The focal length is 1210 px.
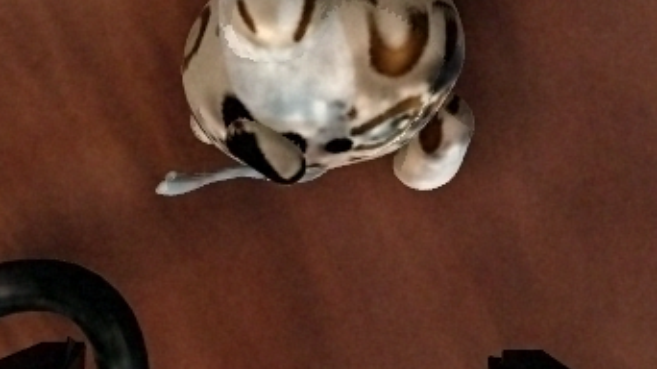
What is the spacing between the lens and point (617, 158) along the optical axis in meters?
0.215

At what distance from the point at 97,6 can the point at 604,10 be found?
8.5 centimetres

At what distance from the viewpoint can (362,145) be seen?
0.182 meters

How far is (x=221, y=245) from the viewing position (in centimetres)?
22.2

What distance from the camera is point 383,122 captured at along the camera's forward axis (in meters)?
0.179

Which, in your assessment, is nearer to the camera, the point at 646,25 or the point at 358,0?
the point at 358,0

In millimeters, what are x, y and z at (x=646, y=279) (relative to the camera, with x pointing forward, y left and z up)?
(226, -59, -18)

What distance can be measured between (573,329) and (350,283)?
1.72 inches

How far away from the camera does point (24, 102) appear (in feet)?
0.688

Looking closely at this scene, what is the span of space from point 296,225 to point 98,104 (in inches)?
1.63

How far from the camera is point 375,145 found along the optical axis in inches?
7.21

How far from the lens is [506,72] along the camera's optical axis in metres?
0.208

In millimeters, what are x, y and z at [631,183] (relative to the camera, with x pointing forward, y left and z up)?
(217, -54, 0)

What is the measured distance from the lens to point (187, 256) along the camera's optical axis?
223mm

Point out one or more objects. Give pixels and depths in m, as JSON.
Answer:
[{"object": "spotted plush toy", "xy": [327, 14], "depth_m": 0.172}]
